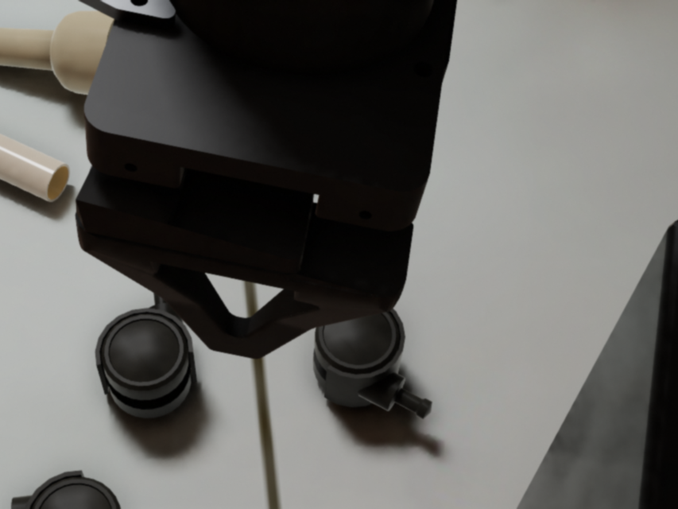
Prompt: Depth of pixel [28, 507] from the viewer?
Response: That's 43.4 cm.

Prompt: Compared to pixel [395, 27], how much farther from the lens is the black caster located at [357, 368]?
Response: My estimate is 24.1 cm.

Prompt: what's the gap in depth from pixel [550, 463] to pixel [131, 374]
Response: 12.5 cm.

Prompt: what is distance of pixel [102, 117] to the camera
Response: It's about 21.7 cm away.

